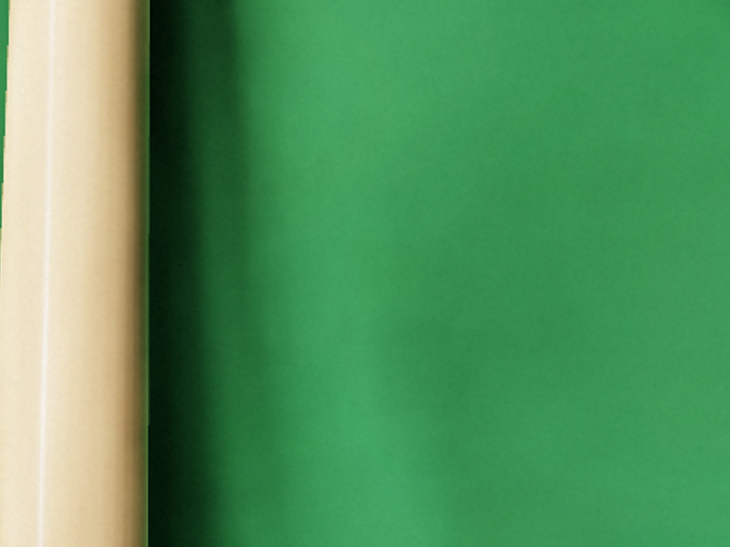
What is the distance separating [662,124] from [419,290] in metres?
0.028

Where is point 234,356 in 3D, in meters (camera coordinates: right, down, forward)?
(-0.012, 0.008, 0.188)

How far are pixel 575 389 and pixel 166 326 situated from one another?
3.8 cm

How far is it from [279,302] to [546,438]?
0.028 metres

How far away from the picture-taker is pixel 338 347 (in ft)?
0.621

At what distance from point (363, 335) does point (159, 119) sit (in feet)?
0.089

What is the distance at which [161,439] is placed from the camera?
187 millimetres

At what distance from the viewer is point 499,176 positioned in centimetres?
19.2

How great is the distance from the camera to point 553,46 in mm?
194

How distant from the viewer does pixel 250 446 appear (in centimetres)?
18.8

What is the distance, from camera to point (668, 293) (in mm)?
194

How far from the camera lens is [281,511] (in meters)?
0.188

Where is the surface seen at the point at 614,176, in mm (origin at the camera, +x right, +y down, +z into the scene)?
(23, -9, 194)

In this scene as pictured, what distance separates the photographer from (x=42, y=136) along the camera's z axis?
6.70 inches

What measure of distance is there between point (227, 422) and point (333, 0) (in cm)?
4.0

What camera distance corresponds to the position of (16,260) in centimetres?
17.0

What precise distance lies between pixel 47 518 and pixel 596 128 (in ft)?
0.211

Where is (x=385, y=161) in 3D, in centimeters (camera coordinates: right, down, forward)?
(0.2, -1.0, 19.1)
